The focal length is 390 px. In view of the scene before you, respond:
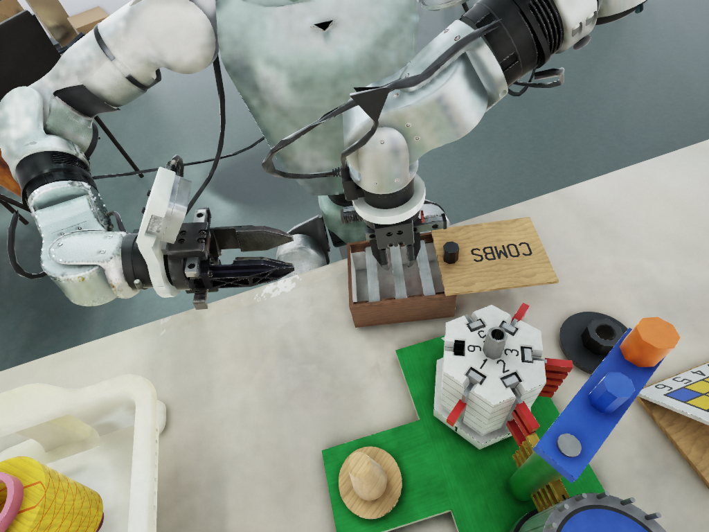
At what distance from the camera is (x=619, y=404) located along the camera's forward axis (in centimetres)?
21.4

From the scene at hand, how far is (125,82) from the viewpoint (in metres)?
0.391

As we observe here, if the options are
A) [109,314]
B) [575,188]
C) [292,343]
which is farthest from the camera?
[109,314]

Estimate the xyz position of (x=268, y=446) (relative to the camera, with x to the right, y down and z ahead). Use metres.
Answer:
(-0.087, 0.182, 0.393)

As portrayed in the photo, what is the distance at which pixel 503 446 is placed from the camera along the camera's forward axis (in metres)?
0.348

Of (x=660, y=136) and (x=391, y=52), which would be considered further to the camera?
(x=660, y=136)

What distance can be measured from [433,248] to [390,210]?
157mm

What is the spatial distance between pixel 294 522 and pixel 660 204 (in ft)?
1.869

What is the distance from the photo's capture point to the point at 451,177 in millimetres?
1737

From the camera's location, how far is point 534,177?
1.659 m

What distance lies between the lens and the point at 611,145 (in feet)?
5.605

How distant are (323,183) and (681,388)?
1.525 ft

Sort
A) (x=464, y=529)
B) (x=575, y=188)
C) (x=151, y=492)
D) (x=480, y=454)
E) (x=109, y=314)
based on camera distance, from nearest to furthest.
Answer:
(x=151, y=492)
(x=464, y=529)
(x=480, y=454)
(x=575, y=188)
(x=109, y=314)

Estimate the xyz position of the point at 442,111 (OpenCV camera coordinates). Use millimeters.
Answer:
(59, -105, 263)

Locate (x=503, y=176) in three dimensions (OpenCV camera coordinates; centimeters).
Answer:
(64.8, -38.7, 169.0)

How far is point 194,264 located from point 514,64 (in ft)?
0.924

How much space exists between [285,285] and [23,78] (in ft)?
5.537

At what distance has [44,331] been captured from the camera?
1543 millimetres

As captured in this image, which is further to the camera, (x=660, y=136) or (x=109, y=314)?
(x=660, y=136)

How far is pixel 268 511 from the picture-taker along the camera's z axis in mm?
358

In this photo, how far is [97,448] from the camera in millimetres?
365

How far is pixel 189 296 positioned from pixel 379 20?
1394 mm

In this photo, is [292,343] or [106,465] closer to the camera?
[106,465]
